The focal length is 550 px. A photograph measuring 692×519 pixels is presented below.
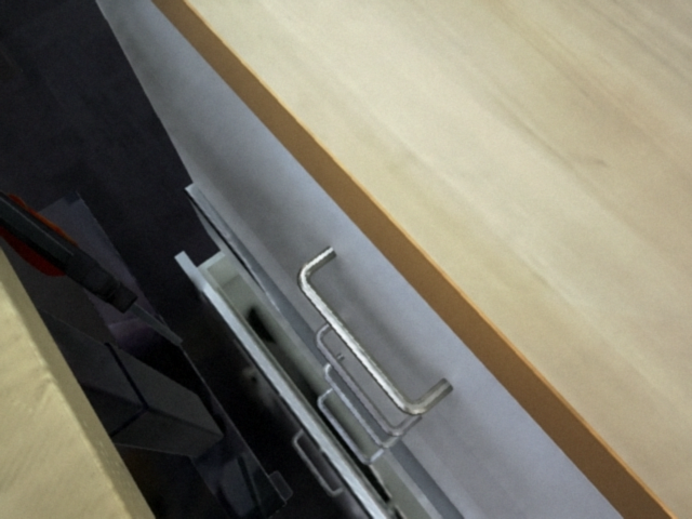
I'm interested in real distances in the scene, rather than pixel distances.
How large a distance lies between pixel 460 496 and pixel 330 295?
0.251 m

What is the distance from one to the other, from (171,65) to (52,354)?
247 mm

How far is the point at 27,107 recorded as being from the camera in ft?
4.258

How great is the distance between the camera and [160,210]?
46.85 inches

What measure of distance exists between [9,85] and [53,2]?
274 mm

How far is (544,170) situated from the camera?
0.683ft

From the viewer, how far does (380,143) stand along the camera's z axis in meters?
0.214

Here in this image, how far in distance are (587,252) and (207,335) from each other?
97.0cm

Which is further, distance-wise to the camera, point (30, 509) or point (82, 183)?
point (82, 183)

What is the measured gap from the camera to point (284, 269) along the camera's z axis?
1.779 ft

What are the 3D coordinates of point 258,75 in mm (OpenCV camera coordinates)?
(-36, -76, 227)

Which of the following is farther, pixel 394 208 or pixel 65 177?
pixel 65 177

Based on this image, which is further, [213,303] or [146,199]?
[146,199]

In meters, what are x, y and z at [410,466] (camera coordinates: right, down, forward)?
(0.072, 0.233, 0.616)

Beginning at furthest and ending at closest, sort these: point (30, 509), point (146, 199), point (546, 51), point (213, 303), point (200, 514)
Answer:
point (146, 199) → point (200, 514) → point (213, 303) → point (546, 51) → point (30, 509)

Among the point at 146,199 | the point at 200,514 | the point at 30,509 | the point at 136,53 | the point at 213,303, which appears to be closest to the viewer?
the point at 30,509

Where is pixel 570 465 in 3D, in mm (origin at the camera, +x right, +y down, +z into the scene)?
(89, 82, 217)

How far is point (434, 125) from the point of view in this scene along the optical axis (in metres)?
0.216

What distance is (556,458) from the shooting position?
22.6cm

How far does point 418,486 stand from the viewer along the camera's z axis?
0.608 metres

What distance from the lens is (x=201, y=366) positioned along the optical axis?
1060 mm

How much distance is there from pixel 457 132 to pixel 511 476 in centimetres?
19.8

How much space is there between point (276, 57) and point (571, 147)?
0.125 meters
